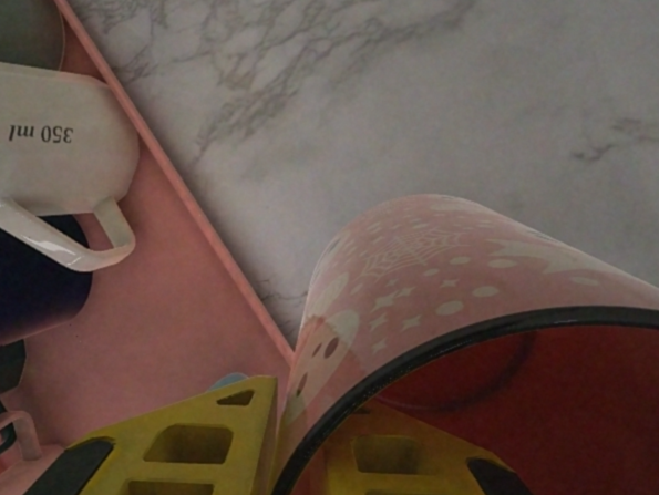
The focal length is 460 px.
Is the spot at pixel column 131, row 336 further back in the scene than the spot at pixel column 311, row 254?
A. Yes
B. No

A

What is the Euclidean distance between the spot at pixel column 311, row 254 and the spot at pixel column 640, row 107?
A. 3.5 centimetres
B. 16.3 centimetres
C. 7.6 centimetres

B

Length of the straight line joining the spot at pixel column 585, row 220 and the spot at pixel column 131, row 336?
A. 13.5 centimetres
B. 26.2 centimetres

B

